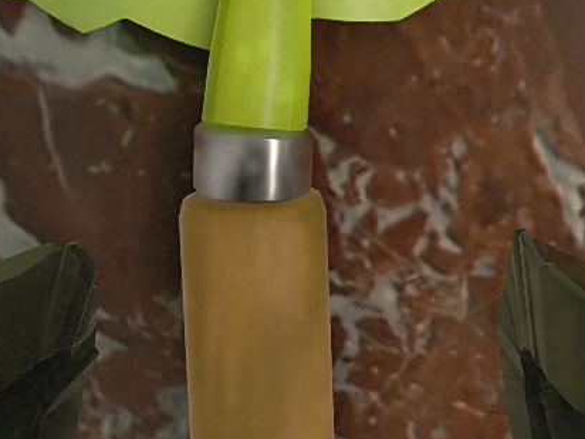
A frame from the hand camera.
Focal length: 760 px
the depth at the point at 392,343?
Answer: 13.3 centimeters.
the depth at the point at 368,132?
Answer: 12.5 centimeters.
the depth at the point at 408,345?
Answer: 13.2 centimeters.
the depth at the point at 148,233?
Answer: 13.0 centimeters.
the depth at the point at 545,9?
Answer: 11.9 centimeters.
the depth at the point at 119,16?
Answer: 11.2 centimeters.
